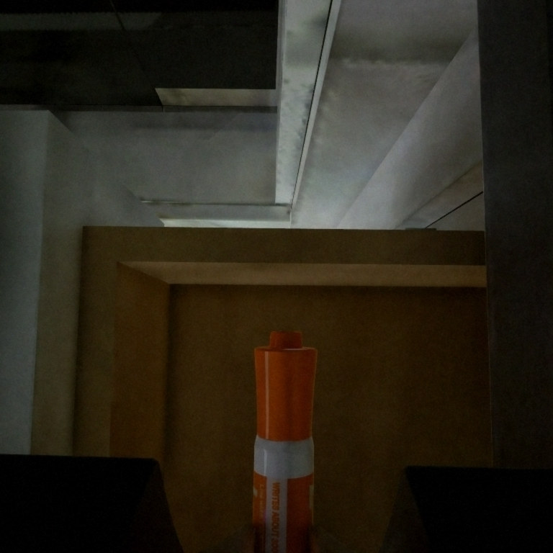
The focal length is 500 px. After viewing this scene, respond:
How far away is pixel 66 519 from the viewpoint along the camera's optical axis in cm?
4.3

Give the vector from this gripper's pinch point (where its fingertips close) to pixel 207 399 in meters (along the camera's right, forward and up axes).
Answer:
(-0.036, 0.107, 0.014)

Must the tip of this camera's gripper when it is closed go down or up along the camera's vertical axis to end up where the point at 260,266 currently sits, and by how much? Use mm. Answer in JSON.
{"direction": "up", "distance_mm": 80}

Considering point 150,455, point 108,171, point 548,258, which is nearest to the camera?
point 548,258

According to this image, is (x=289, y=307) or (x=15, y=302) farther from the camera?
(x=289, y=307)

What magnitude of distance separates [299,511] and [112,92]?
532 millimetres

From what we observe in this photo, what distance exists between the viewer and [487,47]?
5.31 inches

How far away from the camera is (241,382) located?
25.8cm

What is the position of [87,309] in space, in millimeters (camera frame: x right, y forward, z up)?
(-63, 168, -11)

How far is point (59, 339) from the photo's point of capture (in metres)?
0.154

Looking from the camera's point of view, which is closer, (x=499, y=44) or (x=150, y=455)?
(x=499, y=44)

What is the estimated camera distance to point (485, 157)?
0.444 ft

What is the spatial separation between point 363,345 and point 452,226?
86 mm

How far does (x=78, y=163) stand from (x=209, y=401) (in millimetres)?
138

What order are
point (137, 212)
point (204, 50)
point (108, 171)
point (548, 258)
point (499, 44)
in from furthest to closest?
point (204, 50) → point (137, 212) → point (108, 171) → point (499, 44) → point (548, 258)

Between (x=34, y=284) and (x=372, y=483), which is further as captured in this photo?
(x=372, y=483)

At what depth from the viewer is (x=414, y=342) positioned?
0.856 ft

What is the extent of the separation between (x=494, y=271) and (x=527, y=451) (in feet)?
0.144

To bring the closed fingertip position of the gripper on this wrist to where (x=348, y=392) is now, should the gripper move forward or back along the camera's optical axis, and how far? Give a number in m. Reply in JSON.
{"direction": "forward", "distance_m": 0.109}

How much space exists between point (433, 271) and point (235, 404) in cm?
12.4

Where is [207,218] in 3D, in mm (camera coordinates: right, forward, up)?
(-82, 595, 68)

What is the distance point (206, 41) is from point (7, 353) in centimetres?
39.2

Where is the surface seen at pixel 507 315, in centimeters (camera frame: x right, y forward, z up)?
(5.6, 12.2, -0.9)

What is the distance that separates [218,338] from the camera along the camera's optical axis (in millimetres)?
259

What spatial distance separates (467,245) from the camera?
0.173 m

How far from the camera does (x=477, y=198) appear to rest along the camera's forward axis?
0.821 feet

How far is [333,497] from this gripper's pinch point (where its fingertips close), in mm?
113
